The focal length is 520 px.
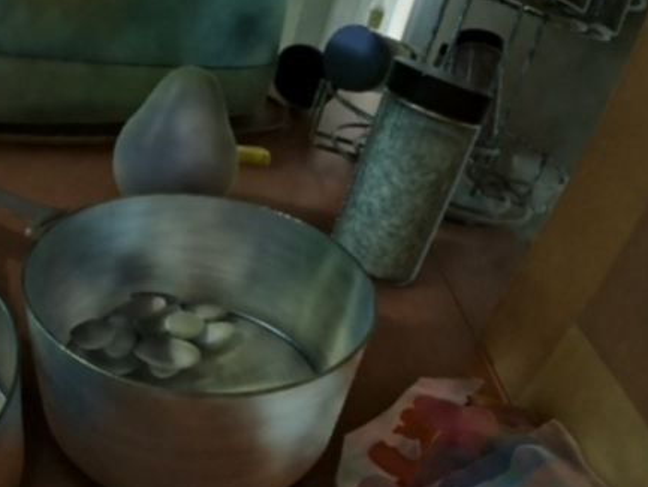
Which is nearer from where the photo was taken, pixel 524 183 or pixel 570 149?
pixel 524 183

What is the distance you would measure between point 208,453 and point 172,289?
3.24 inches

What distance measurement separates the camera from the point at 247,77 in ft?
1.075

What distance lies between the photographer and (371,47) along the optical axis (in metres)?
0.309

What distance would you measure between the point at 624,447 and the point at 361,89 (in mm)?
259

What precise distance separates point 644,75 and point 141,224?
0.172 metres

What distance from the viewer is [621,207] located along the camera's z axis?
5.86 inches

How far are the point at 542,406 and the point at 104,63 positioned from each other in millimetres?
256

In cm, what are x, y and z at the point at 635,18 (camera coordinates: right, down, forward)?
(21.0, -14.9, 28.2)

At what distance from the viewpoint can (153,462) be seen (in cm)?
9.0

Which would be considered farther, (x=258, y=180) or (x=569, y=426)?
(x=258, y=180)

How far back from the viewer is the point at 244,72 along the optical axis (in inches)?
12.70

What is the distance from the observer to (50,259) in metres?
0.118

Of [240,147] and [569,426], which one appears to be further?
[240,147]

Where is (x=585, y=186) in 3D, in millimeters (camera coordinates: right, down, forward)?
(94, -20, 169)

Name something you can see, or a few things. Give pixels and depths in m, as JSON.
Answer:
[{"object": "wire spice rack", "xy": [472, 198], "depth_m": 0.352}, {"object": "metal measuring cup", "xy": [307, 337], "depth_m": 0.156}]

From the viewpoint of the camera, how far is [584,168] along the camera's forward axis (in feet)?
0.563

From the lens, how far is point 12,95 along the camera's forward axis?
0.219 metres
